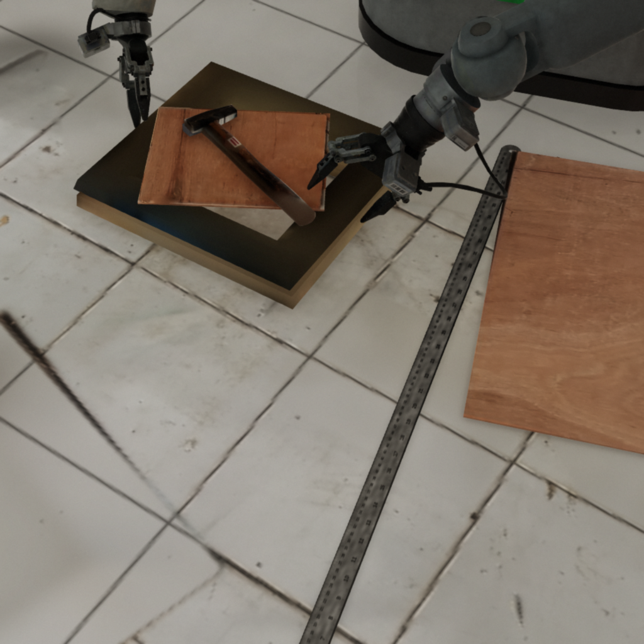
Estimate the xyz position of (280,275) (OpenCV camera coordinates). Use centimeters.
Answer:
(-5.6, -6.2, 153.9)

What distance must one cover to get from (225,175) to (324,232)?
0.17 m

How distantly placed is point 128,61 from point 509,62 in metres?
0.56

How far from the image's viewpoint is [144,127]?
1744 mm

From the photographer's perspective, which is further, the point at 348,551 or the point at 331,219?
the point at 331,219

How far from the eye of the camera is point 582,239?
166.0cm

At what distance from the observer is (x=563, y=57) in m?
1.46

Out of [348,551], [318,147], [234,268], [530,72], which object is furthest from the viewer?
[318,147]

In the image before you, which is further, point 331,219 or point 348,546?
point 331,219

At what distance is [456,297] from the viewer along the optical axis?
1.60m

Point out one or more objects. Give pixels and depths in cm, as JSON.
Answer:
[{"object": "hammer", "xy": [246, 165], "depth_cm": 163.0}, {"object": "long metal ruler", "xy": [397, 446], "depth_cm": 144.2}]

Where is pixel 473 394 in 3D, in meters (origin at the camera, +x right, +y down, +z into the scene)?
(0.195, 0.093, 1.487)

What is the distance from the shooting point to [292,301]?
1.55m

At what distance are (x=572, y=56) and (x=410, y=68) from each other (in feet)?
1.33

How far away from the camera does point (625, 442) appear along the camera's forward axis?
4.724ft

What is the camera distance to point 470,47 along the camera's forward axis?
143.1 cm

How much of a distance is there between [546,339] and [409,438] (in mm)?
244

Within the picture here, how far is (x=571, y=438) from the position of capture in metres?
1.45
